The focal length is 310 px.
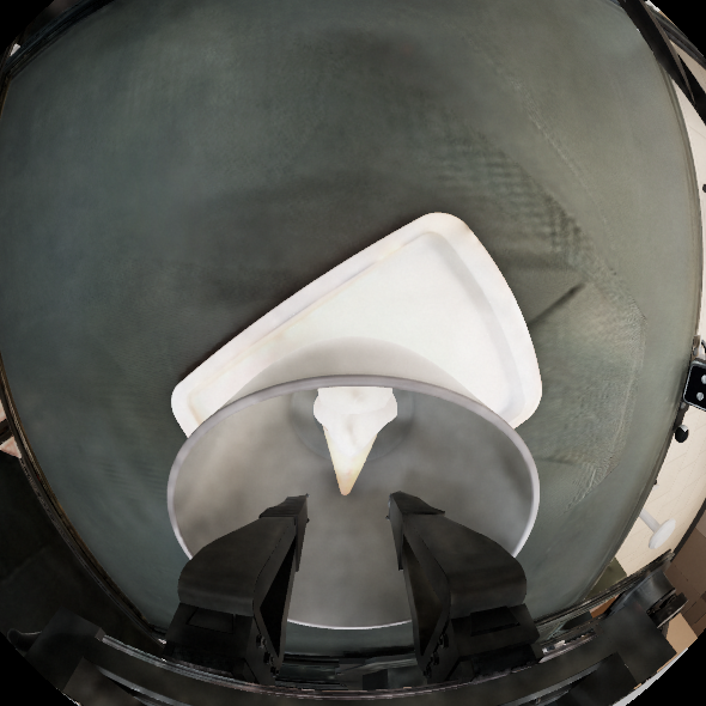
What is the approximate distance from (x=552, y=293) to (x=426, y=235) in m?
0.097

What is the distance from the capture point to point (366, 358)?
8.6 centimetres

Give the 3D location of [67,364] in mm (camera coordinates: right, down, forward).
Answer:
(-238, 12, 185)

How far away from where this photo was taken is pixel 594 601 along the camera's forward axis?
12.04 inches

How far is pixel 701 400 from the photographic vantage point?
0.169 metres

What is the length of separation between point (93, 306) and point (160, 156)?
117 mm

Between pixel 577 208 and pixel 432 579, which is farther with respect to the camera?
pixel 577 208

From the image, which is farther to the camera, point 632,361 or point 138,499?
point 138,499

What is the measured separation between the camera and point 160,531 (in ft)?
0.764

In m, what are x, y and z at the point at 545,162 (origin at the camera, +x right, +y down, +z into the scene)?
(0.126, -0.123, 0.150)

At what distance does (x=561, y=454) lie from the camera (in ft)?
0.691

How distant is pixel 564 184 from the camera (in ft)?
0.505

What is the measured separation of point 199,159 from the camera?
14.9cm

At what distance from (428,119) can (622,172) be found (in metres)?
0.163

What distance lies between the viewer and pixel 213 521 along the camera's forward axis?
0.107 m

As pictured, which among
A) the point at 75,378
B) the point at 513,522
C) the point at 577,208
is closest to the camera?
the point at 513,522

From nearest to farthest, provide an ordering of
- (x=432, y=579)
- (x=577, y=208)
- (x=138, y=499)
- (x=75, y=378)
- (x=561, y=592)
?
(x=432, y=579) < (x=577, y=208) < (x=75, y=378) < (x=138, y=499) < (x=561, y=592)

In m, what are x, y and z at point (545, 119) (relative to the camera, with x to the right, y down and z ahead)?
(0.130, -0.156, 0.141)

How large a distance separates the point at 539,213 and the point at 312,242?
0.470 ft

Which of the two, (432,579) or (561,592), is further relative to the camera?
(561,592)

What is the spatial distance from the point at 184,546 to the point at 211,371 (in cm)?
10.9

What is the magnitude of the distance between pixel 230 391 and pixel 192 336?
4.3 cm

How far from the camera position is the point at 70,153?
13.7cm
